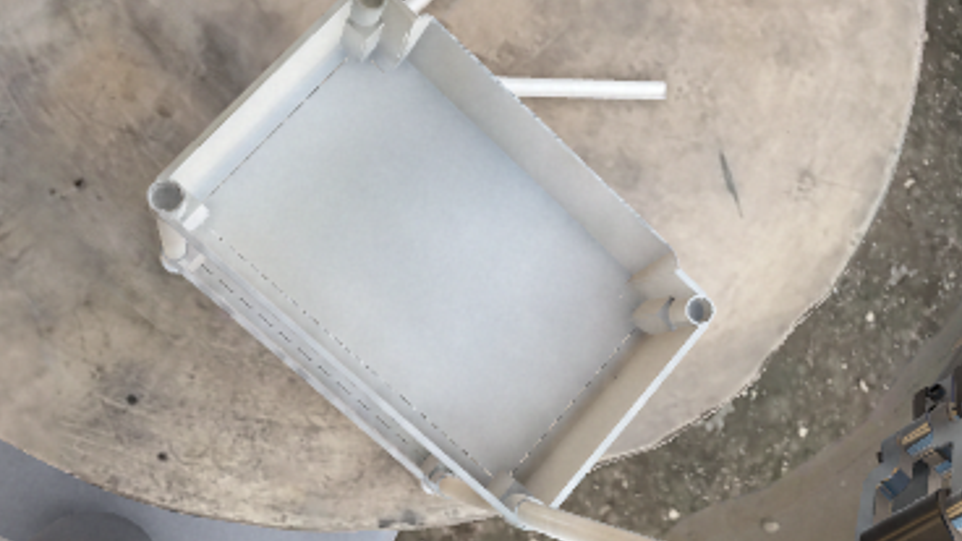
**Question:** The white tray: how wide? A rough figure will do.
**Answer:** Around 19 centimetres

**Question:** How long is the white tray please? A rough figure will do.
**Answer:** Around 28 centimetres

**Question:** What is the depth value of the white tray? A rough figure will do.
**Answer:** Around 79 centimetres

